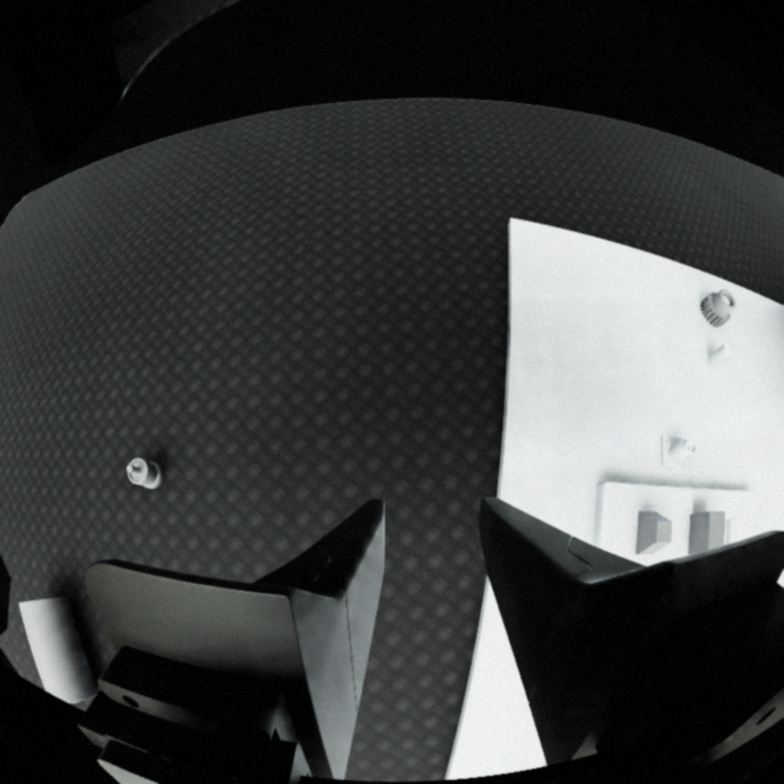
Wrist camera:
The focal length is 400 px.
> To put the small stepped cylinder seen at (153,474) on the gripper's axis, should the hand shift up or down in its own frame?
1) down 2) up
1
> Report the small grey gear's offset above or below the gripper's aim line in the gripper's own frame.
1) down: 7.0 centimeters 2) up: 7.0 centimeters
2
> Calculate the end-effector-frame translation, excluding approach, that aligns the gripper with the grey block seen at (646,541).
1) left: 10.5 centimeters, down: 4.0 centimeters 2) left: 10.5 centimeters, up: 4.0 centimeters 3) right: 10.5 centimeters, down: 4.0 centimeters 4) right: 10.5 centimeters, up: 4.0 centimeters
3
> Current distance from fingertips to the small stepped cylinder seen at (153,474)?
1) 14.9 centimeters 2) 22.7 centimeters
1
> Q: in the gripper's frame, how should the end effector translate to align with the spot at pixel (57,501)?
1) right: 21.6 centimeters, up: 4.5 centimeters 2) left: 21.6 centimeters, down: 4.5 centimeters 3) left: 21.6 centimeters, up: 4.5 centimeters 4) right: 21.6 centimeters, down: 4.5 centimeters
2
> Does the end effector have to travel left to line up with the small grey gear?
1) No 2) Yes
1
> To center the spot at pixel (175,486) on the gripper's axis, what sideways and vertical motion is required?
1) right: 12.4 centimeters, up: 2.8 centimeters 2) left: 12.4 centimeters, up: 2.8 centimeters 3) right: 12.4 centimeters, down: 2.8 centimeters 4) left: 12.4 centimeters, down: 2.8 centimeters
4
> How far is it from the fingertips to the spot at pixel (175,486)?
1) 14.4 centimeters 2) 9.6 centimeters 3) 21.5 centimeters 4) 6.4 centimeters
1
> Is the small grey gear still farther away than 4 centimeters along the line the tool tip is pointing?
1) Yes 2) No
1
